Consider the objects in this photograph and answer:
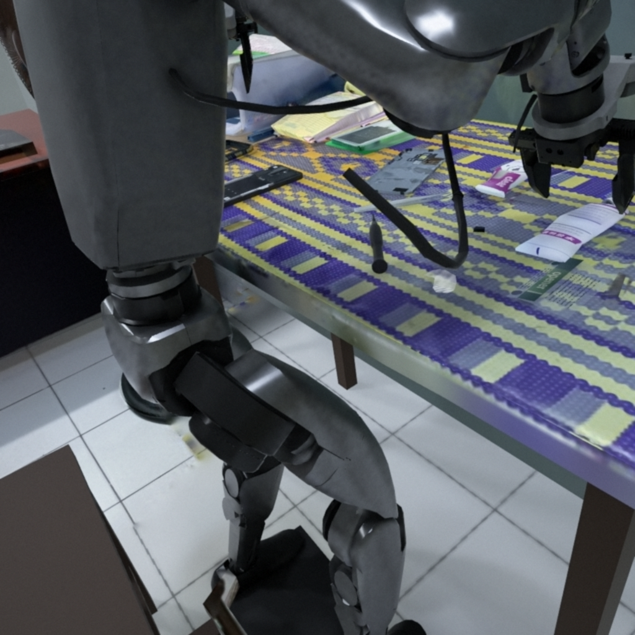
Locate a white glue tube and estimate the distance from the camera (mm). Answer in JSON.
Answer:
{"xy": [552, 246], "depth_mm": 510}

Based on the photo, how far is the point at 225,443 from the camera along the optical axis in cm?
52.1

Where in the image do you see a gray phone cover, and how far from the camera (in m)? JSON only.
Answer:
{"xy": [426, 160], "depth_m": 0.771}

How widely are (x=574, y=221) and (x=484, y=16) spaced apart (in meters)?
0.311

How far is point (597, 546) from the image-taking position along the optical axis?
0.495m

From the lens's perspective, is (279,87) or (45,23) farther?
(279,87)

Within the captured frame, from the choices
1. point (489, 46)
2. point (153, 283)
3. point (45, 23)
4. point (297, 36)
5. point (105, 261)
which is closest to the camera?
point (489, 46)

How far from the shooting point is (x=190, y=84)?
0.421 metres

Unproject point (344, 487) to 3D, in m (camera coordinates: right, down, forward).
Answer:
(0.032, 0.201, 0.643)

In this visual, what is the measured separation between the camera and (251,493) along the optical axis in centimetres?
94.6

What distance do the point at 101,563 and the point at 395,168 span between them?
643mm

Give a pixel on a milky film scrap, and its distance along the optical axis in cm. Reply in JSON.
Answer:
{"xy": [449, 283], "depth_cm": 49.8}

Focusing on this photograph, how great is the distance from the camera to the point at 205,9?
40.7cm

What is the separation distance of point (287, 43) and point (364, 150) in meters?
0.523

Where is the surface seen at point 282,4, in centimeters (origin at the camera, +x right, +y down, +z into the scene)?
(-2.0, -17.6, 30.6)

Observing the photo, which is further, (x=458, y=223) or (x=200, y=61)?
(x=200, y=61)

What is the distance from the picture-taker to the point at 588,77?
0.407 metres

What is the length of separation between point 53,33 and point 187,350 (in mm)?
297

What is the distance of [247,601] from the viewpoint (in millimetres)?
1049

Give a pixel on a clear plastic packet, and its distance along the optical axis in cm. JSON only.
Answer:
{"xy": [566, 289], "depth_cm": 46.4}

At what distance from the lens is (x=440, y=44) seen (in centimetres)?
28.1

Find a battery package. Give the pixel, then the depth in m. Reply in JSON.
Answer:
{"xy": [356, 142], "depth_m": 0.851}
